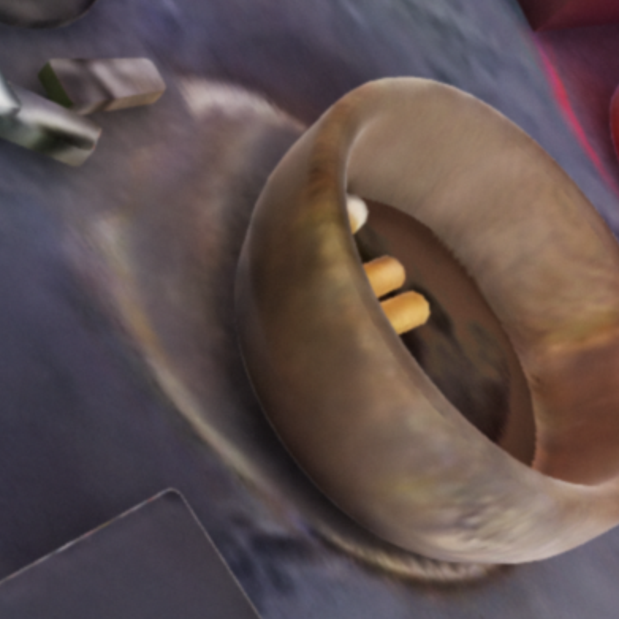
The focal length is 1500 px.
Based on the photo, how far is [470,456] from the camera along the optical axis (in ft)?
0.939

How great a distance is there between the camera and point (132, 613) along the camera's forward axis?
0.688ft

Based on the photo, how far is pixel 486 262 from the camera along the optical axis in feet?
1.244

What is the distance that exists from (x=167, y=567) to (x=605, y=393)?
0.169 m

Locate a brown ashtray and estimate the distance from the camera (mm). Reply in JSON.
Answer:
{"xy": [448, 461], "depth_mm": 287}

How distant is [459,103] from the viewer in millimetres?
354

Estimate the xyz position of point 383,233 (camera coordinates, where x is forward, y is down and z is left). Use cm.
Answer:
(36.5, -1.8, -1.8)

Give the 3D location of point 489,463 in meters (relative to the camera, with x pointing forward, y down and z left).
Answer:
(0.287, 0.029, -0.035)

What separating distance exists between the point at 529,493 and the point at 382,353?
0.041m

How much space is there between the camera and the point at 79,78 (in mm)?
330

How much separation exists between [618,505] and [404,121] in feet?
0.332

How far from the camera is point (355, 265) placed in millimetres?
289

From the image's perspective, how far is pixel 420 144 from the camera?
0.358 meters

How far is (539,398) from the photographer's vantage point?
37.0 cm
